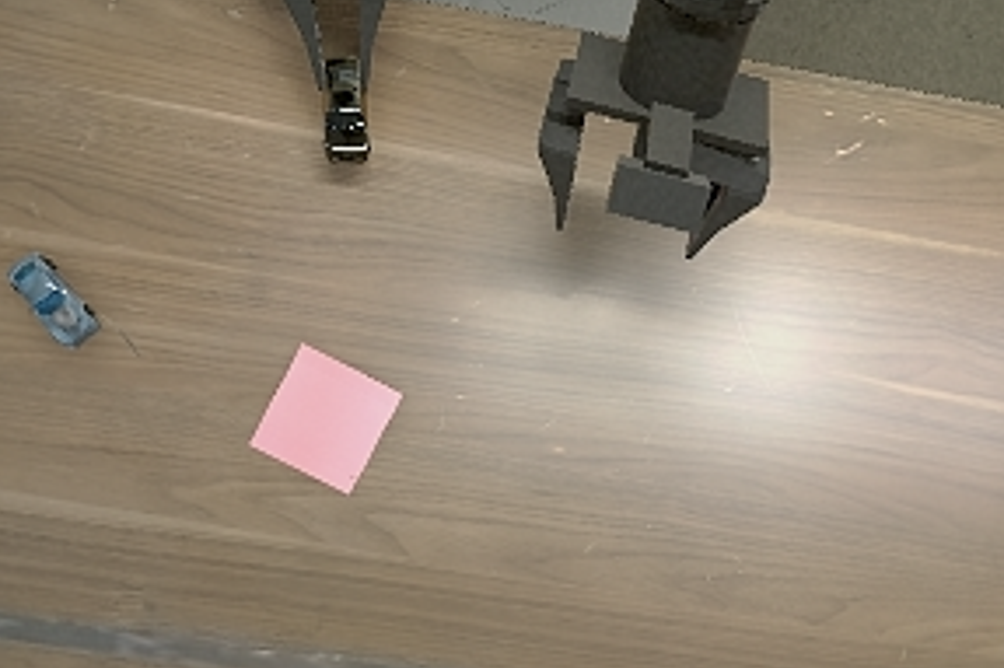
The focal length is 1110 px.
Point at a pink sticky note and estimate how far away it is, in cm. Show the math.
Location: (341, 403)
Endpoints: (301, 469), (352, 367)
Size in the image = √((352 - 301)² + (469 - 367)²) = 114 px
Actual size ≈ 7.7 cm
Distance = focal length · actual size / size in the image = 1110 · 7.7 / 114 = 75.0 cm
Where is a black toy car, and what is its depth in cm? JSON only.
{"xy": [351, 120], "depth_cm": 73.6}
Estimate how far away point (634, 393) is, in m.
0.772
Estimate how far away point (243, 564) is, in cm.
74.2
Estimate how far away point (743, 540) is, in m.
0.763
